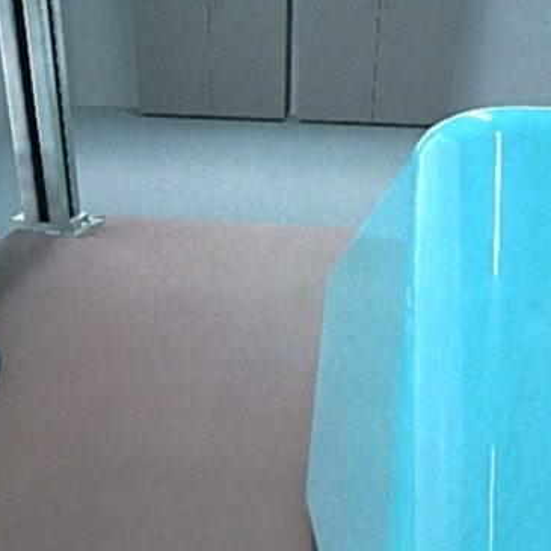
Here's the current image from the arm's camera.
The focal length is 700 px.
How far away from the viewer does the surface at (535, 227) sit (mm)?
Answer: approximately 100 mm
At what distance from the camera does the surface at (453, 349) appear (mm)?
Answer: approximately 100 mm
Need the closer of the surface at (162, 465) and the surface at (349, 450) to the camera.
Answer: the surface at (349, 450)
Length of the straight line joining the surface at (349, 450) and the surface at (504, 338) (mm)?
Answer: approximately 78 mm
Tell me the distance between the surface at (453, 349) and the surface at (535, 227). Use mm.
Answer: approximately 21 mm
